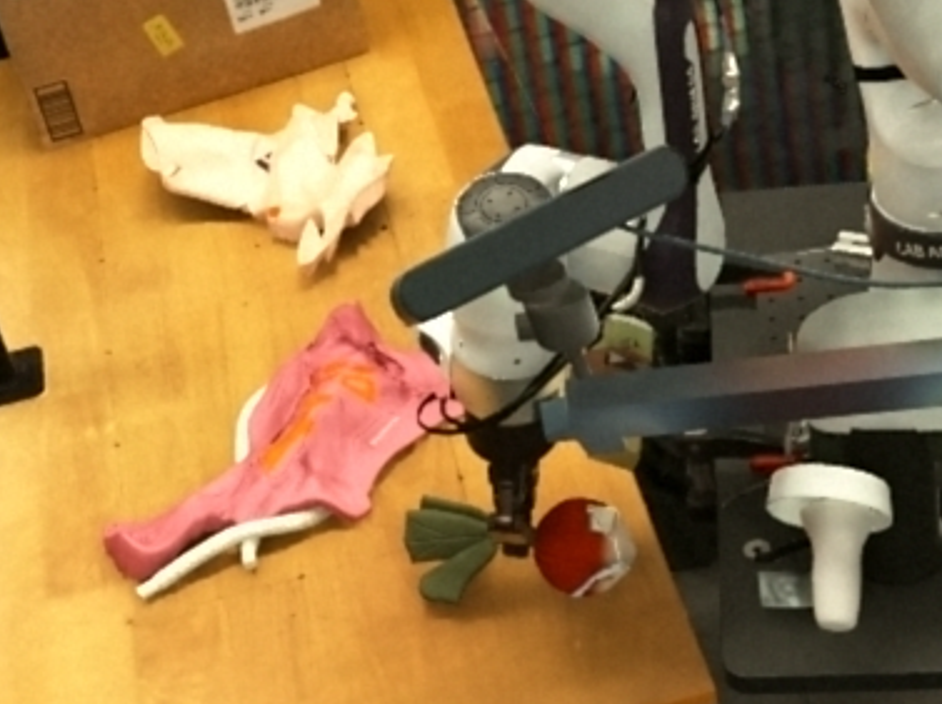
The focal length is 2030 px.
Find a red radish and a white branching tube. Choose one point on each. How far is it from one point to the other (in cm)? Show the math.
Red radish: pixel (580, 550), depth: about 158.9 cm
White branching tube: pixel (243, 535), depth: about 174.7 cm
Gap in the image plane: about 27.4 cm
Depth gap = 174.7 - 158.9 = 15.8 cm
Distance = sqrt(gap in the image plane^2 + depth gap^2) = sqrt(27.4^2 + 15.8^2) = 31.6 cm
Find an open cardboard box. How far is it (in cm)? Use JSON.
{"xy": [108, 56], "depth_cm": 226.5}
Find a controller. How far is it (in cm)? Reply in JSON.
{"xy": [855, 490], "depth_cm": 146.9}
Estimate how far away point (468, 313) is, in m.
1.439
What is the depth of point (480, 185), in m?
1.432
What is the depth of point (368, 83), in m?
2.311
